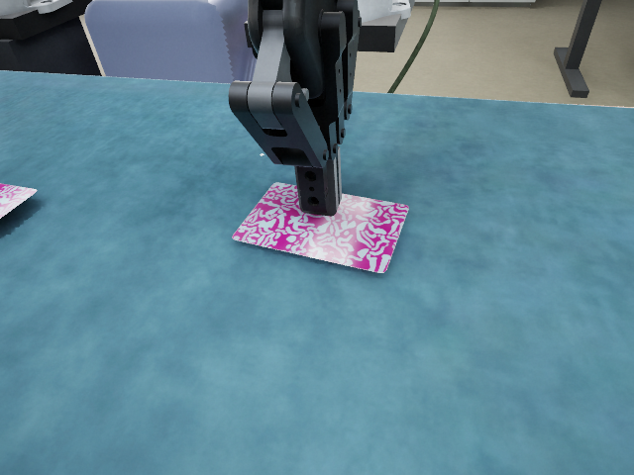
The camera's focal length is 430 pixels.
Input: need distance the spot at pixel x=511, y=116 to the spot at pixel x=126, y=309
Answer in cm. Number only.
Output: 30.2
Input: need distance the spot at pixel x=244, y=111 to the spot at pixel x=28, y=470
Answer in cm. Number only.
Output: 15.0
Input: need distance the spot at pixel x=389, y=438 to the spot at pixel x=539, y=391
Answer in cm. Number only.
Output: 6.1
Input: Need to know the nearer one: the spot at pixel x=511, y=116 or the spot at pixel x=244, y=111.
Output: spot at pixel x=244, y=111
Input: Is the spot at pixel x=28, y=470 set back farther from the camera than the spot at pixel x=126, y=309? True or false?
Output: false
Input: What distance separates the spot at pixel x=449, y=213 from the camera, in cm? Number only.
Output: 24.7
Input: How far back from the lens is the spot at pixel x=539, y=391, in cm? Number only.
Output: 16.3
